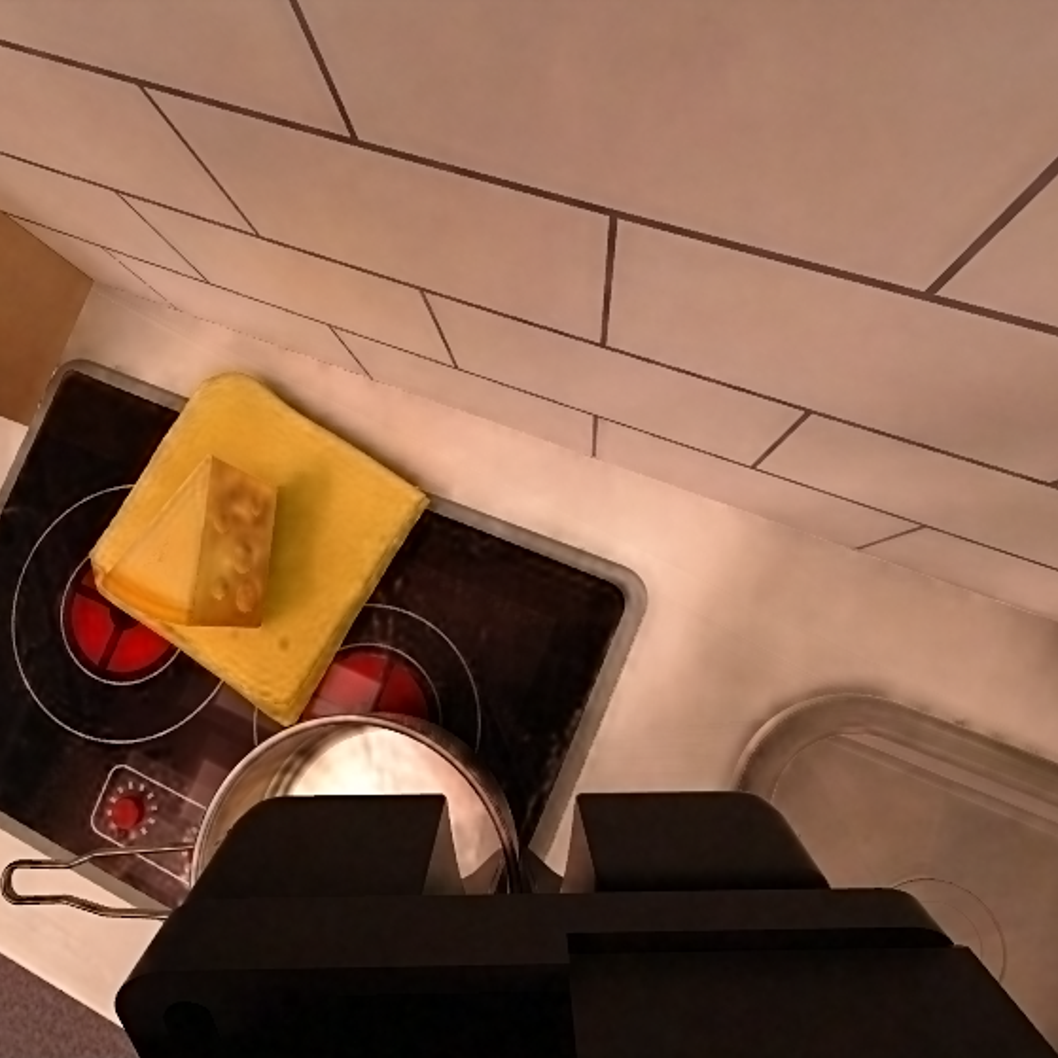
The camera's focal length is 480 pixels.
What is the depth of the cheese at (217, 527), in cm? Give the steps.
Real size ≈ 5.7 cm
Opposite edges: (171, 622), (246, 471)
Size in pixels = √((246 - 171)² + (622 - 471)²) = 169 px
Distance = focal length × real size / size in pixels = 480 × 5.7 / 169 = 16.2 cm
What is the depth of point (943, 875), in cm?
21.9
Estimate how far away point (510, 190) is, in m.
0.085
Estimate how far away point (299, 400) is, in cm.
20.6
